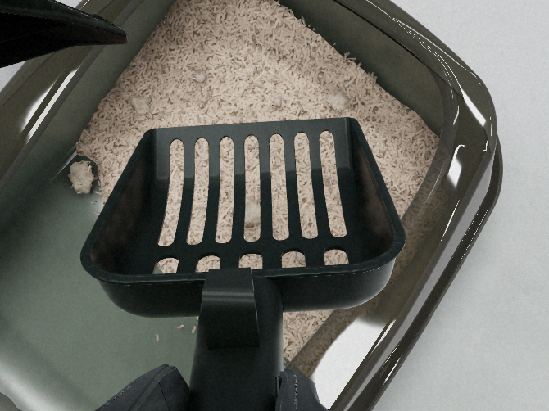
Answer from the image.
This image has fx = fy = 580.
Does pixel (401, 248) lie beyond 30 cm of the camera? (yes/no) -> no
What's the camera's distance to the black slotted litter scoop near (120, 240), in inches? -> 8.4 in
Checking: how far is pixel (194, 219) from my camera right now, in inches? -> 14.6 in
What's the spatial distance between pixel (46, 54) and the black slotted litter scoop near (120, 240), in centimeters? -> 14.4 cm
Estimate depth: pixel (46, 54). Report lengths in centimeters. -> 30.4 cm
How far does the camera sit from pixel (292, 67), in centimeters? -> 38.5 cm
